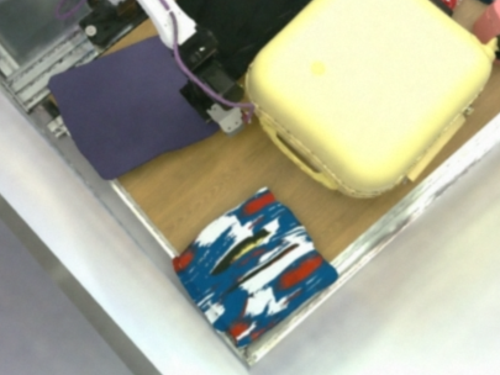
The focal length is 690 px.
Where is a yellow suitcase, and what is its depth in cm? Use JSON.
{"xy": [336, 73], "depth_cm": 133.8}
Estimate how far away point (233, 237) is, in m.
1.477
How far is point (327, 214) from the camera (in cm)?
152.7
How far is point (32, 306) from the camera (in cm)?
122.2
